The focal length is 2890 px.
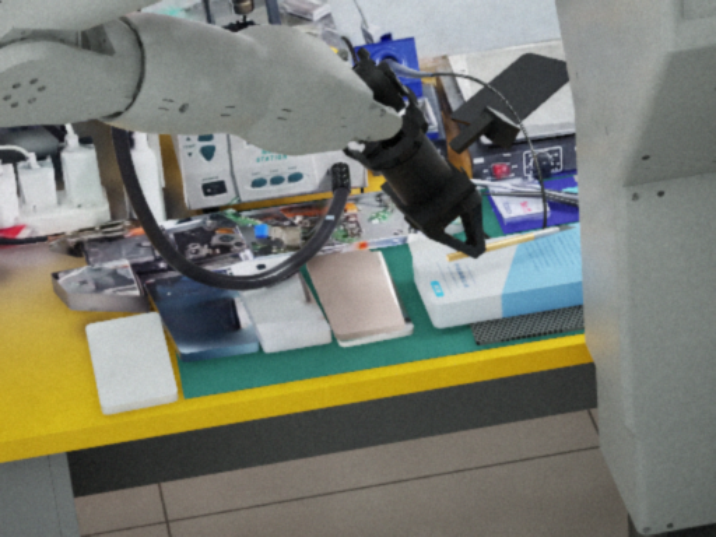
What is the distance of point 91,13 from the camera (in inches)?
93.03

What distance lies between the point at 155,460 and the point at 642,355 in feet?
3.376

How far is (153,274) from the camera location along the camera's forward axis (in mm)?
2959

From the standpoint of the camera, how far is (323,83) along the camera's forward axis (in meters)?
2.620

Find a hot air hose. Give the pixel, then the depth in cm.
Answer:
(167,249), 282.8 cm

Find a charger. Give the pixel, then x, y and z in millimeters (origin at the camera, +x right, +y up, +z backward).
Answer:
(73, 162), at (-298, 111, -3028)

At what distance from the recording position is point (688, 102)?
2.367 m

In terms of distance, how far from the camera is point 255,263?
2.954 meters

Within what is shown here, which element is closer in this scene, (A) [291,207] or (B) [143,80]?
(B) [143,80]

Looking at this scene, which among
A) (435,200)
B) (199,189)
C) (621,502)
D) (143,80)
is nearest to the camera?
(143,80)

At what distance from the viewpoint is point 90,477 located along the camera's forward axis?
3.498m

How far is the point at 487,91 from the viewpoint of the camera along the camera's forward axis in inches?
123.72

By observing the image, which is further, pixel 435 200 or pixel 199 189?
pixel 199 189

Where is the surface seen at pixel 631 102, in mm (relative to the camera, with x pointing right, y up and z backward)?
(227, 138, -2401)

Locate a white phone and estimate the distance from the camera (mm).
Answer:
(150,381), 2804 mm

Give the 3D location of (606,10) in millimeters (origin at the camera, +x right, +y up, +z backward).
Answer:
(209, 218, -2438)

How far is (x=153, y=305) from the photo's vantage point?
2.925 metres

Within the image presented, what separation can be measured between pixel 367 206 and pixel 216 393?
1.172ft

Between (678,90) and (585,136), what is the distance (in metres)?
0.283

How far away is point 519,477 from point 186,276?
112.6cm
